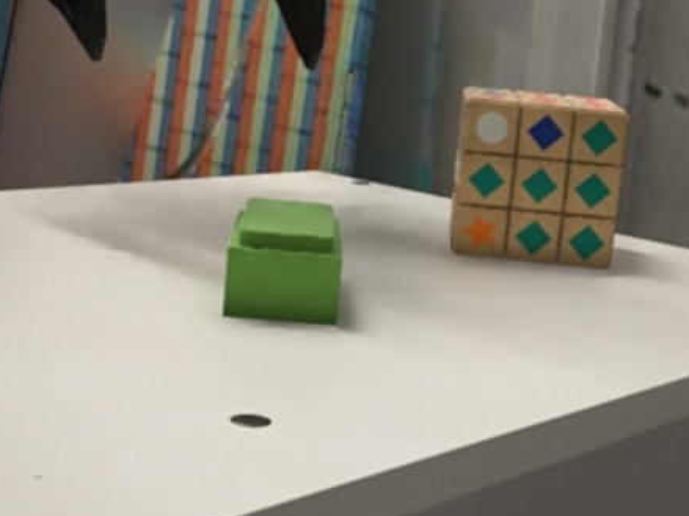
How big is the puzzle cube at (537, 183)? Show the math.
True size: about 6.3 cm
Opposite edges: (530, 261), (547, 94)
Size in pixels = sqrt((547 - 530)^2 + (261 - 94)^2) = 168 px
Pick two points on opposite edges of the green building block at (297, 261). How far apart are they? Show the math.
True size: about 3.1 cm
Opposite edges: (227, 256), (342, 265)
Size in pixels = sqrt((342 - 227)^2 + (265 - 256)^2) = 115 px
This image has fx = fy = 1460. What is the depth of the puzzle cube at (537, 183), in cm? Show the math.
Distance = focal length * true size / size in pixels = 1460 * 6.3 / 168 = 54.8 cm
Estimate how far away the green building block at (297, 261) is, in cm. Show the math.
Distance = focal length * true size / size in pixels = 1460 * 3.1 / 115 = 39.4 cm
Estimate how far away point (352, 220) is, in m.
0.57
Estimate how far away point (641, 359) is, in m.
0.40
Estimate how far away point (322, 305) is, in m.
0.40
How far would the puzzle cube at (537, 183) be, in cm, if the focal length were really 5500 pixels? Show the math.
Distance = focal length * true size / size in pixels = 5500 * 6.3 / 168 = 206.2 cm
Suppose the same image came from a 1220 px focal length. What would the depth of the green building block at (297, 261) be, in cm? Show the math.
Distance = focal length * true size / size in pixels = 1220 * 3.1 / 115 = 32.9 cm
